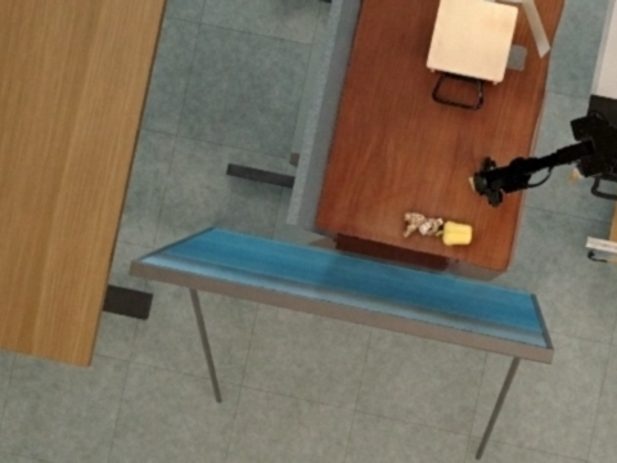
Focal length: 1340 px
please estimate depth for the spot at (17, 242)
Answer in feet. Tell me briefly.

Estimated at 9.1 feet.

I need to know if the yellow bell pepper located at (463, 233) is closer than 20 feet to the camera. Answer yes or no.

yes

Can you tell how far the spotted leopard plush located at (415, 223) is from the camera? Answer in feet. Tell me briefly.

8.8 feet.

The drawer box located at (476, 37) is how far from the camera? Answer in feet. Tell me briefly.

The drawer box located at (476, 37) sits about 8.5 feet away.

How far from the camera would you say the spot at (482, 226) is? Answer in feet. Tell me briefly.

Approximately 8.8 feet.

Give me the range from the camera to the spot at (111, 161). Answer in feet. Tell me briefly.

It's about 9.1 feet away.

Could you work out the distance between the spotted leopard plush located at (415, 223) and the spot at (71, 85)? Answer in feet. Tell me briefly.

They're about 2.5 feet apart.

